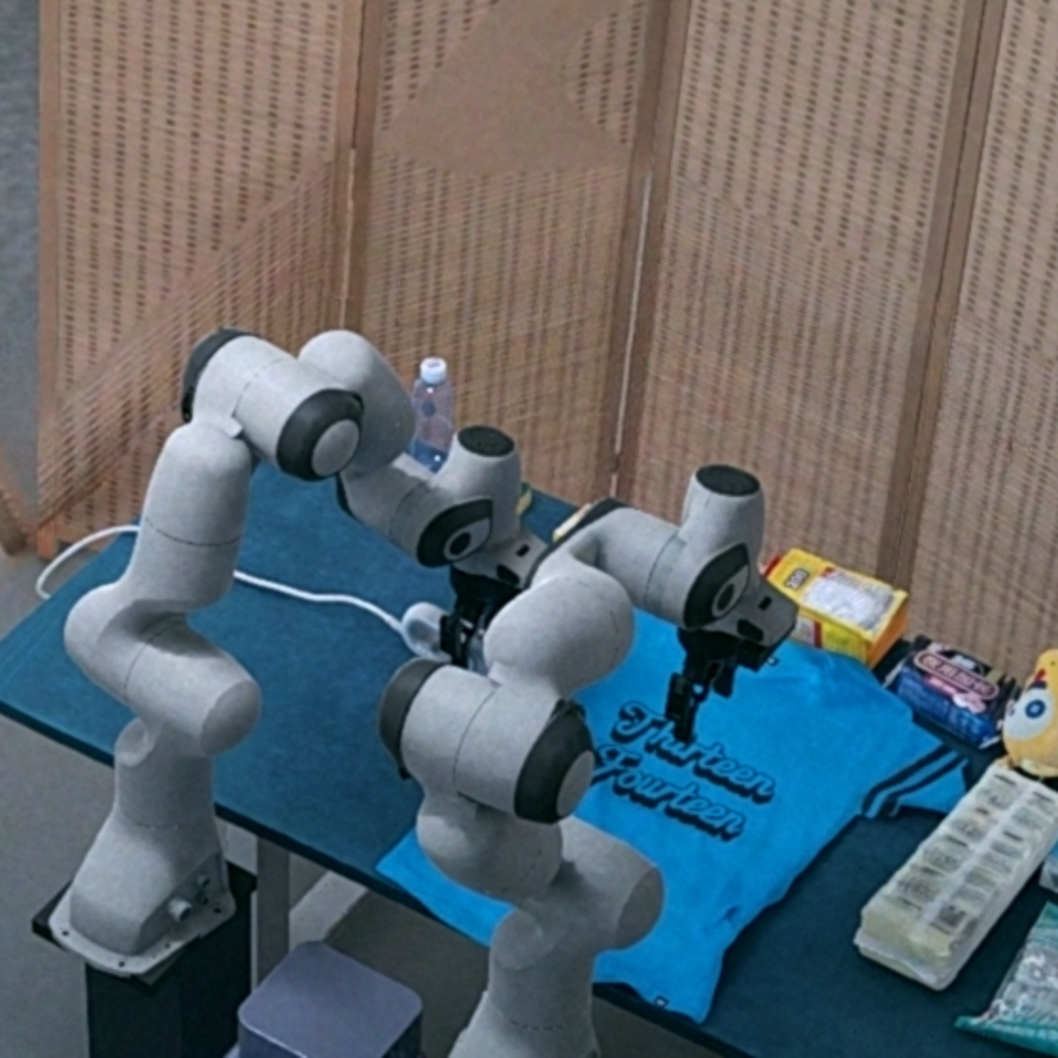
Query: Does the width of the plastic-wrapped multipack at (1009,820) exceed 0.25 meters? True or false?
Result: False
